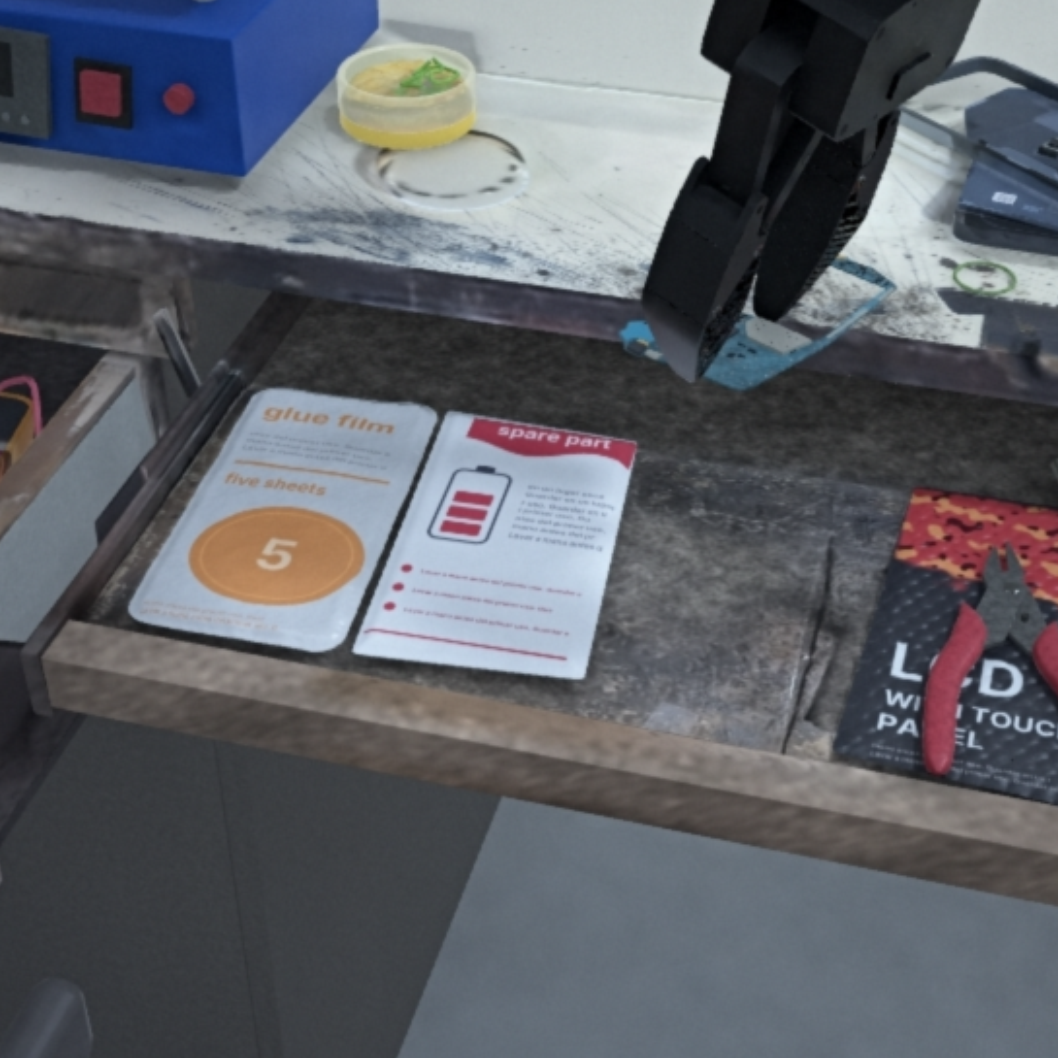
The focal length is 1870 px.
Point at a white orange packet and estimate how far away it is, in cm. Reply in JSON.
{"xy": [286, 556], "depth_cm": 76.9}
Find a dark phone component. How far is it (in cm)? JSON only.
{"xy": [1002, 197], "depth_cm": 83.8}
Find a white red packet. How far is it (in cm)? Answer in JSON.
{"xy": [464, 556], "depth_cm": 77.2}
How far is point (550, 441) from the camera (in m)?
0.838
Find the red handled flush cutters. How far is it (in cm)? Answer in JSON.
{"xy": [983, 629], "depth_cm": 73.7}
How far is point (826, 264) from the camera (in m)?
0.709
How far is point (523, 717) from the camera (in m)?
0.700
